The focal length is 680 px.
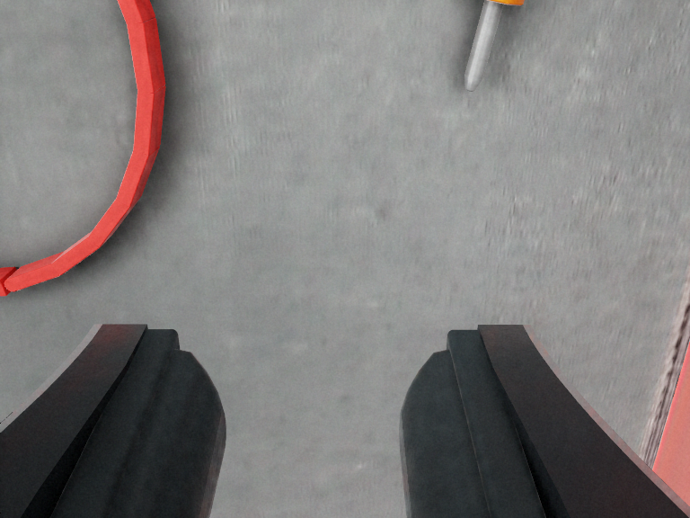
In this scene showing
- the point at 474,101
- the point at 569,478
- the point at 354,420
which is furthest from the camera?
the point at 354,420

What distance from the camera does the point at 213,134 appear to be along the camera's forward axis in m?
0.167

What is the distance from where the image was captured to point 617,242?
0.168 meters

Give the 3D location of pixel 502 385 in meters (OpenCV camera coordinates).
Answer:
(0.018, 0.014, 0.077)

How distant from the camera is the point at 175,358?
0.284 feet

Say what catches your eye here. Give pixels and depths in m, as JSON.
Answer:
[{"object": "pin", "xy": [473, 80], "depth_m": 0.146}, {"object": "red ring", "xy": [153, 85], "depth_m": 0.154}]

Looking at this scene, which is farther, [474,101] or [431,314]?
[431,314]

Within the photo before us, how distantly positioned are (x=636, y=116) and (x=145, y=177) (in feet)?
0.382

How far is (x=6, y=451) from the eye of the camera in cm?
6.7

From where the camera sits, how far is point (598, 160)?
6.26 inches

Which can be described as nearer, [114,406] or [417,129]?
[114,406]

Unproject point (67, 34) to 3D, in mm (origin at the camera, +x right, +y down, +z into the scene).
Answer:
(-65, -52, 160)

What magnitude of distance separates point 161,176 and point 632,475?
138 millimetres

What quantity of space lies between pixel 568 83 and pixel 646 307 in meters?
0.063

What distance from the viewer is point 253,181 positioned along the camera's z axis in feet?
0.561

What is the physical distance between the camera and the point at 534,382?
0.256 ft

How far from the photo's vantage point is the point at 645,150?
0.157 m

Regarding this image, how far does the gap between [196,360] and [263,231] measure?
0.300 ft
